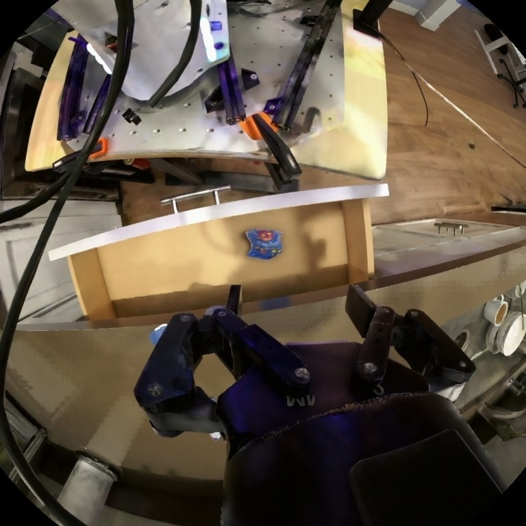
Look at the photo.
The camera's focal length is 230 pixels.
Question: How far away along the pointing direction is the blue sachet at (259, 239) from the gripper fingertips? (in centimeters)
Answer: 23.8 cm

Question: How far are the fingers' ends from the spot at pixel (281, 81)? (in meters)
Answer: 0.293 m

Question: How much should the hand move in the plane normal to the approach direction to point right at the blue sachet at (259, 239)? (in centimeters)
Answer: Left: 2.3 cm, then down: 1.3 cm

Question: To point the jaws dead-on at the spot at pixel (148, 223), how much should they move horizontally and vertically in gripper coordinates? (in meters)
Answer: Left: 0.183 m, then up: 0.034 m

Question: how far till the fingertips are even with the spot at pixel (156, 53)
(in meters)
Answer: 0.053 m

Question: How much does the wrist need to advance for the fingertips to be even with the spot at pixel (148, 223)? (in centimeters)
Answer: 14.8 cm

